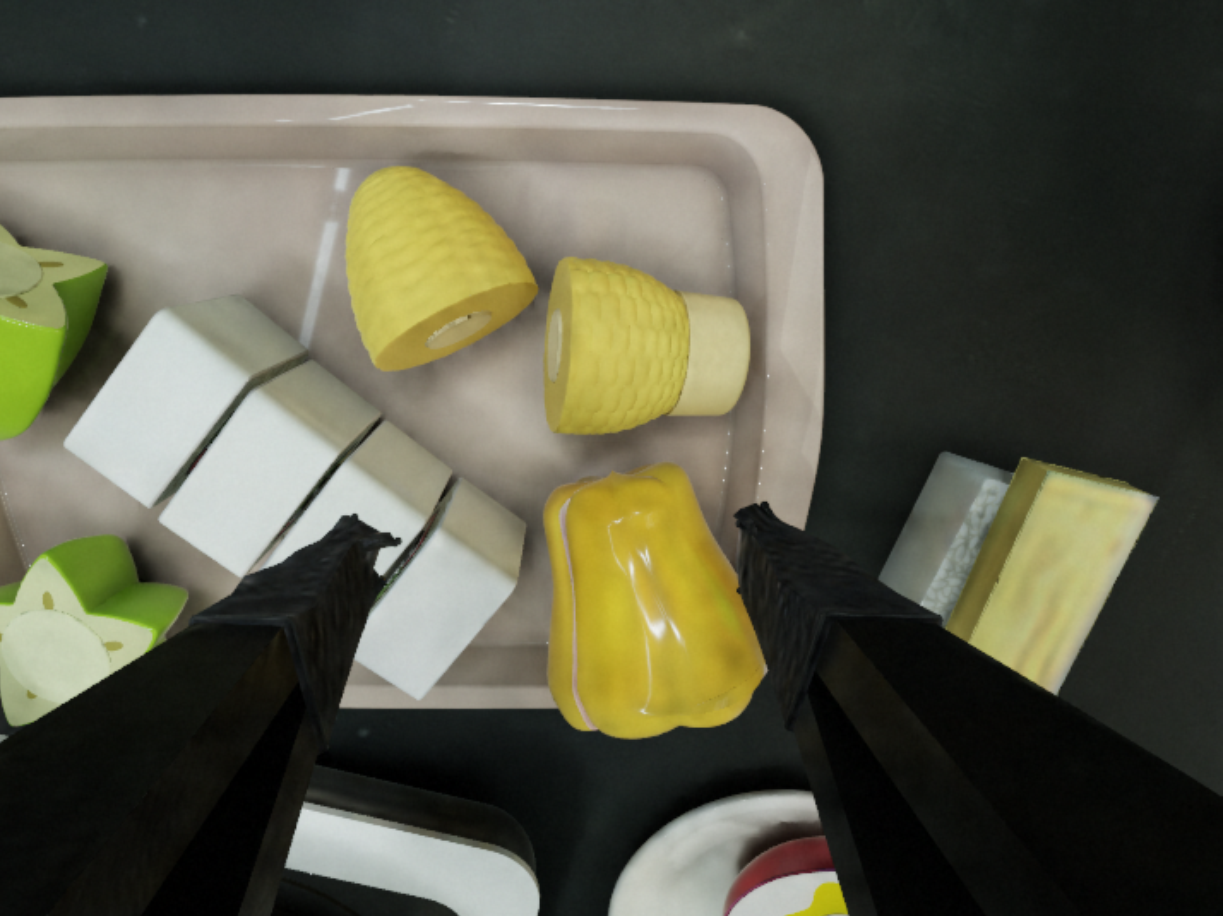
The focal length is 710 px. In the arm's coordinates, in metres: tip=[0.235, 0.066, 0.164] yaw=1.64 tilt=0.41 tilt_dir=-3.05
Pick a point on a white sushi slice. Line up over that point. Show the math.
White sushi slice: at (295, 410)
Going straight down, the gripper lands at: (569, 414)
Offset right in the image ~ -0.056 m
Offset up in the image ~ 0.009 m
Image right, in the arm's axes = (cos(yaw), sin(yaw)) = (cos(1.64), sin(1.64)) = (-0.069, 0.998)
Image up, in the arm's axes = (-sin(yaw), cos(yaw)) = (-0.998, -0.069)
Move = offset right * image right + offset up * image up = -0.056 * (-0.069, 0.998) + 0.009 * (-0.998, -0.069) = (-0.005, -0.057) m
New position = tip + move = (0.235, 0.066) + (-0.005, -0.057) = (0.230, 0.009) m
Distance to move = sqrt((-0.005)**2 + (-0.057)**2) = 0.057 m
Lined up to begin with (within 0.02 m)? 0.057 >= 0.02, so no
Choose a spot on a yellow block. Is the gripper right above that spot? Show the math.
Yellow block: at (1038, 594)
Going straight down, the gripper lands at: (569, 414)
Offset right in the image ~ 0.105 m
Offset up in the image ~ -0.033 m
Image right, in the arm's axes = (cos(yaw), sin(yaw)) = (cos(1.64), sin(1.64)) = (-0.069, 0.998)
Image up, in the arm's axes = (-sin(yaw), cos(yaw)) = (-0.998, -0.069)
Move = offset right * image right + offset up * image up = 0.105 * (-0.069, 0.998) + (-0.033) * (-0.998, -0.069) = (0.026, 0.107) m
New position = tip + move = (0.235, 0.066) + (0.026, 0.107) = (0.261, 0.173) m
Distance to move = sqrt(0.026**2 + 0.107**2) = 0.110 m
Lined up (within 0.02 m)? 0.110 >= 0.02, so no
